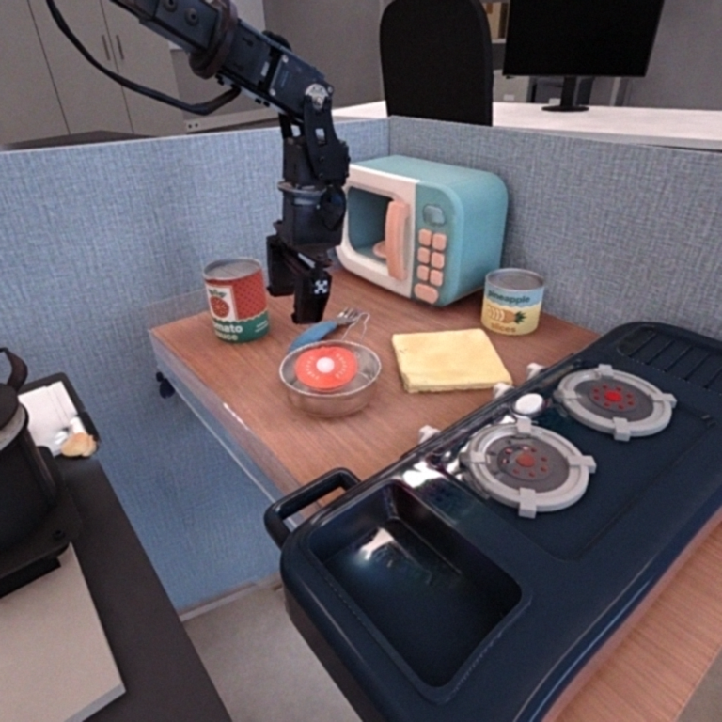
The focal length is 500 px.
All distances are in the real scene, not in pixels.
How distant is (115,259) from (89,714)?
55.3 centimetres

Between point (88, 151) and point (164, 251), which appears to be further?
point (164, 251)

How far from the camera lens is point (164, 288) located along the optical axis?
0.718 meters

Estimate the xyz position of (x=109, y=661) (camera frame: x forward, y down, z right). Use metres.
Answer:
(0.279, 0.168, -0.140)

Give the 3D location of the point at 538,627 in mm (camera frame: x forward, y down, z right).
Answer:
(247, 131, 87)

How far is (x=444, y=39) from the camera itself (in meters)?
1.351

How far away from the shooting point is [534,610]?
0.254 metres

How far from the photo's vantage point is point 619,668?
273mm

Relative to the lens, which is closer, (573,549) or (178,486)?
(573,549)

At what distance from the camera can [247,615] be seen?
1051 millimetres

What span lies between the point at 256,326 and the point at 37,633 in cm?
35.3

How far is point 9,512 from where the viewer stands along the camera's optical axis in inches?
12.19

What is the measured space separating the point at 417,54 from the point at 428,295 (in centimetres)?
115.9

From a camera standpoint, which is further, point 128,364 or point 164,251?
point 128,364

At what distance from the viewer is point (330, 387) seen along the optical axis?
470mm

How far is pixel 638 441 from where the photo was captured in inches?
14.30

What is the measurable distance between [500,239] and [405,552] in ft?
1.446
